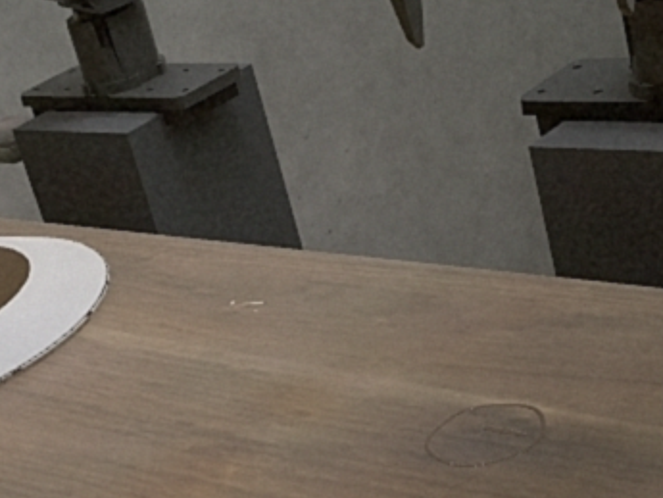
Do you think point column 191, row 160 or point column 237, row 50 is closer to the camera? point column 191, row 160
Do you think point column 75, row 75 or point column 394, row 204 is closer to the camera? point column 75, row 75
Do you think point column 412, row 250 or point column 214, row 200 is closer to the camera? point column 214, row 200
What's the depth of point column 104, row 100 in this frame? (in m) around 1.29 m
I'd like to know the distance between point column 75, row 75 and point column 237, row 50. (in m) around 0.71 m
